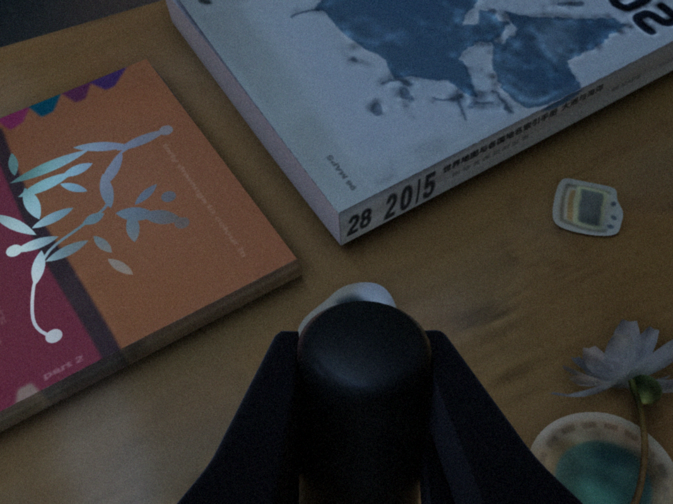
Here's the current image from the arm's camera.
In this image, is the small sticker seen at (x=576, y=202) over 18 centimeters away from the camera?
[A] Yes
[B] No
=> A
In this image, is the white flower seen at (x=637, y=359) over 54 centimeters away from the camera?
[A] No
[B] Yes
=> A
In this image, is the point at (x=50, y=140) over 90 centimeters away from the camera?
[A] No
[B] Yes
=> A
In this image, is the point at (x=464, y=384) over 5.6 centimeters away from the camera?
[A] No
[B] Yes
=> B
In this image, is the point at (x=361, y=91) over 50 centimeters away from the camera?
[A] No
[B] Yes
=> A
